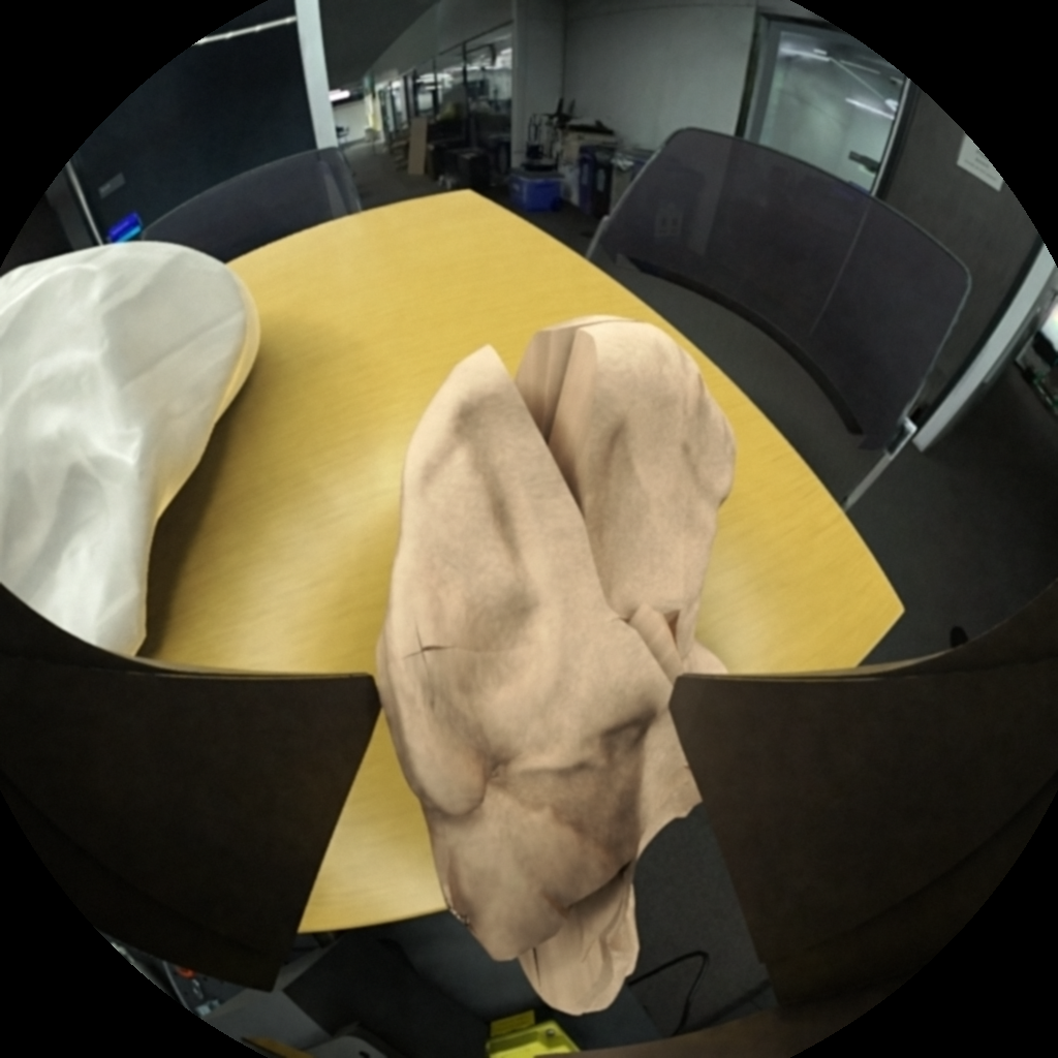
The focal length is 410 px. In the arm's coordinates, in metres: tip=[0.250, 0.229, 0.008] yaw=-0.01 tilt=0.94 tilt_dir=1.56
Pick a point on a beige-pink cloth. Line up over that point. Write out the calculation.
Beige-pink cloth: pixel (485, 638)
Spot straight below the gripper: (524, 705)
Error right in the image ~ -0.009 m
Error up in the image ~ 0.012 m
Image right, in the arm's axes = (cos(yaw), sin(yaw)) = (cos(-0.01), sin(-0.01)) = (1.000, -0.010)
Image up, in the arm's axes = (-sin(yaw), cos(yaw)) = (0.010, 1.000)
Move = error right * image right + error up * image up = -0.009 * (1.000, -0.010) + 0.012 * (0.010, 1.000) = (-0.009, 0.012) m
Target = tip + move = (0.250, 0.229) + (-0.009, 0.012) = (0.241, 0.241) m
Length of the move = sqrt((-0.009)**2 + 0.012**2) = 0.015 m
Lined up already (within 0.02 m)? 0.015 < 0.02, so yes
